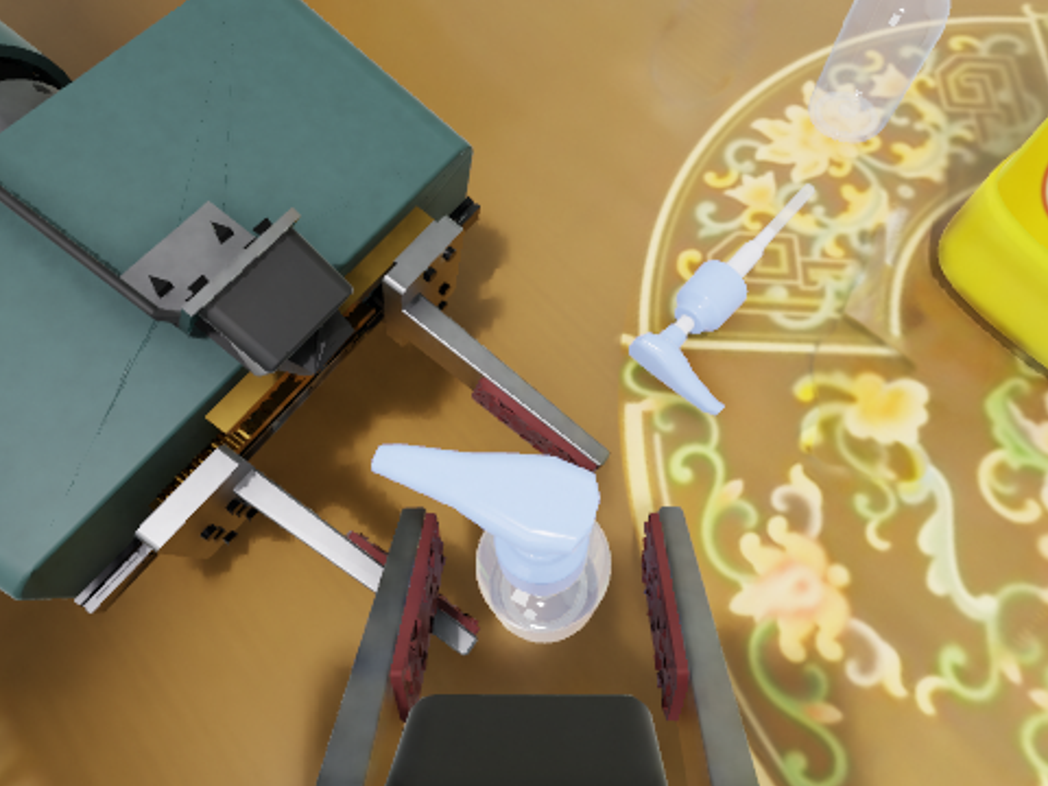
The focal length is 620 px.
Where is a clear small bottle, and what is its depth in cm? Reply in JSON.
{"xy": [874, 38], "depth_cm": 23.0}
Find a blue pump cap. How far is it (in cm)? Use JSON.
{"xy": [496, 487], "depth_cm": 10.2}
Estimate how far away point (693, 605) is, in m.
0.115
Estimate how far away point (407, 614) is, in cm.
11.5
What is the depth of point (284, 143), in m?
0.153
